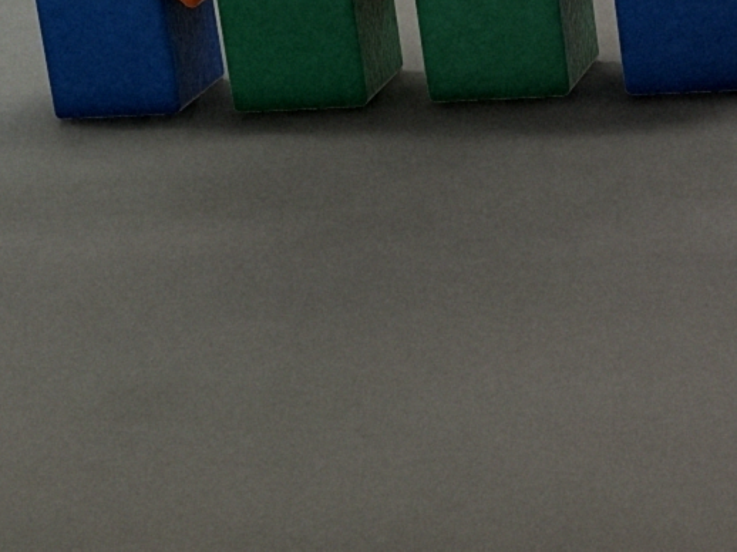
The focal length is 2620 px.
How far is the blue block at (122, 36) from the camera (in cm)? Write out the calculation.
Actual span ≈ 6.5 cm
Endpoints: (44, 49), (216, 22)
Span in pixels = √((216 − 44)² + (49 − 22)²) = 174 px
Depth = focal length × actual span ÷ span in pixels = 2620 × 6.5 ÷ 174 = 97.9 cm
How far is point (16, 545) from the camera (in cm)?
58.2
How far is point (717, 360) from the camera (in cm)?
62.4
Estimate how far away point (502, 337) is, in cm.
66.0
